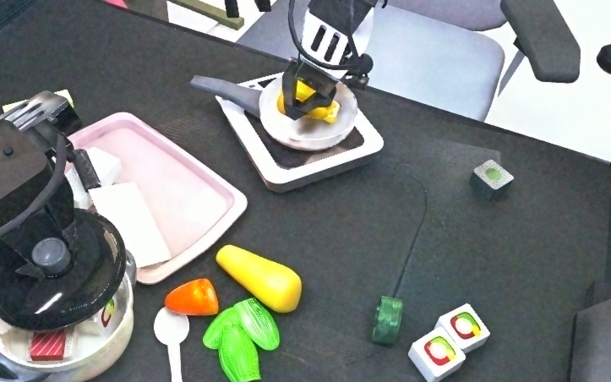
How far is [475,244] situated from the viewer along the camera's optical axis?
658mm

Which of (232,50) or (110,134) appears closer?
(110,134)

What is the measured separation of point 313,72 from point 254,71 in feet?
0.964

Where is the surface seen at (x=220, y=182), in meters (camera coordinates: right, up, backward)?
(-0.094, 0.009, -0.669)

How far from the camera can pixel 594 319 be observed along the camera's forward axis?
566 mm

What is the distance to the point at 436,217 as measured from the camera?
26.69 inches

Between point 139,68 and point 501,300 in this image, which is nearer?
point 501,300

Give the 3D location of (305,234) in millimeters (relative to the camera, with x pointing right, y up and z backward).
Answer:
(0, -47, -648)

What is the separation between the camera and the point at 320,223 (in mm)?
659

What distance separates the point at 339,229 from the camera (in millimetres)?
656

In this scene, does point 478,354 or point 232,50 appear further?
point 232,50

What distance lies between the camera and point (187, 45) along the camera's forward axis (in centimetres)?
84.2

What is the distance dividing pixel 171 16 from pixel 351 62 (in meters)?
1.757

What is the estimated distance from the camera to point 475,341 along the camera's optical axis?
0.558 m

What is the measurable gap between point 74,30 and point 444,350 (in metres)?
0.651

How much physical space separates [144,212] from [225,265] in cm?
10.9

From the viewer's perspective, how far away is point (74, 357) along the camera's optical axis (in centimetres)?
53.3
